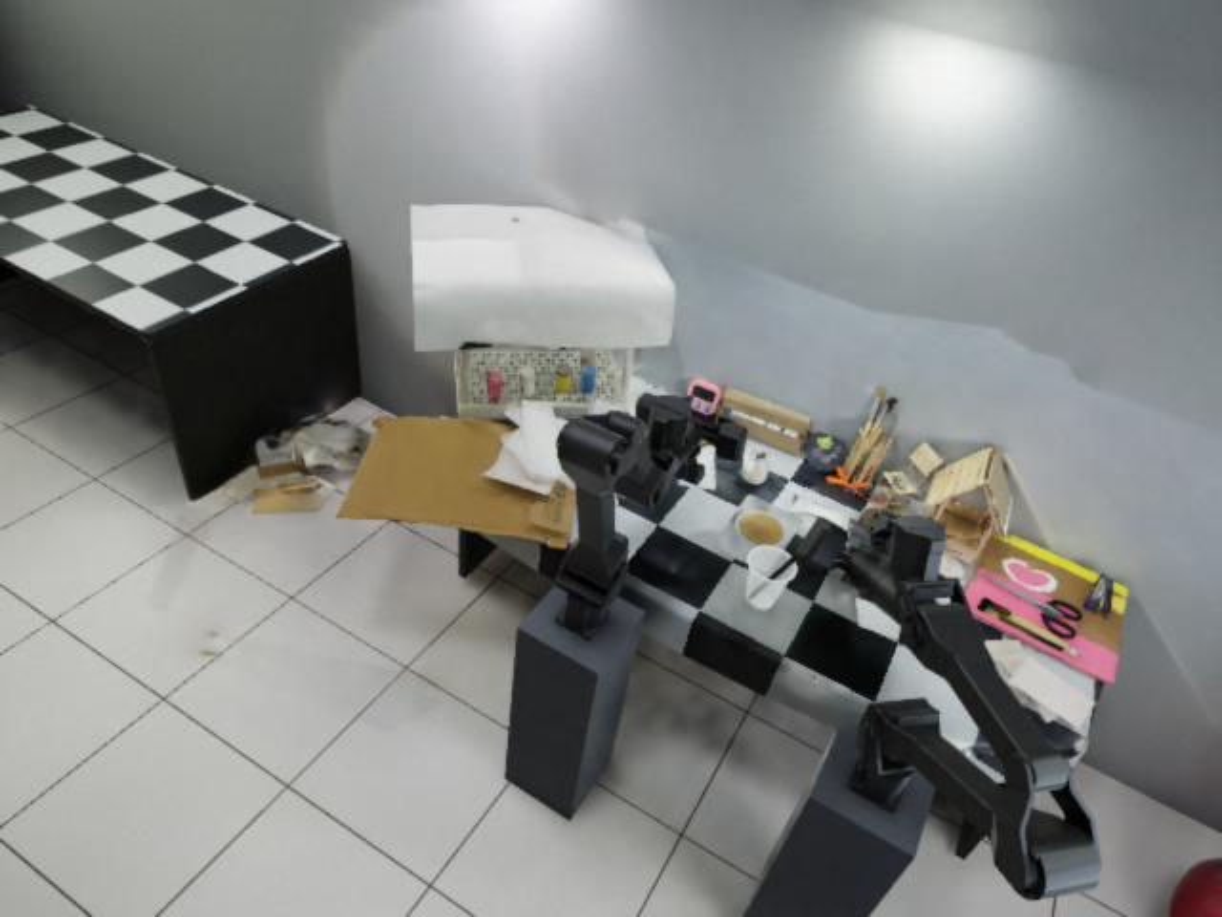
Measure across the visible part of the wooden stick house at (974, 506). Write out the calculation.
True size ~ 14.6 cm
Endpoints: (954, 462), (988, 538)
Size in the image = sqrt((988 - 954)**2 + (538 - 462)**2) = 83 px
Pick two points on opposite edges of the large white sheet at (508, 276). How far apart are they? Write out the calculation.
True size ~ 44.5 cm
Endpoints: (412, 278), (667, 275)
Size in the image = sqrt((667 - 412)**2 + (278 - 275)**2) = 255 px
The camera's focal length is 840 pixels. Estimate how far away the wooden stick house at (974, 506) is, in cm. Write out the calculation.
Distance = focal length * true size / size in the image = 840 * 14.6 / 83 = 147.8 cm
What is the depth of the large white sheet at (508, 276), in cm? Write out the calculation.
Distance = focal length * true size / size in the image = 840 * 44.5 / 255 = 146.6 cm
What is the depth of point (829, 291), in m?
1.454
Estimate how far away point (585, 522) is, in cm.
108.9
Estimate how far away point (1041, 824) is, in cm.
81.3
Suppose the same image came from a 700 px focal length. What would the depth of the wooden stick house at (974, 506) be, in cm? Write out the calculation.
Distance = focal length * true size / size in the image = 700 * 14.6 / 83 = 123.1 cm
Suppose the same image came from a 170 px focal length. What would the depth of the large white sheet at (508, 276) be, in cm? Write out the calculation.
Distance = focal length * true size / size in the image = 170 * 44.5 / 255 = 29.7 cm
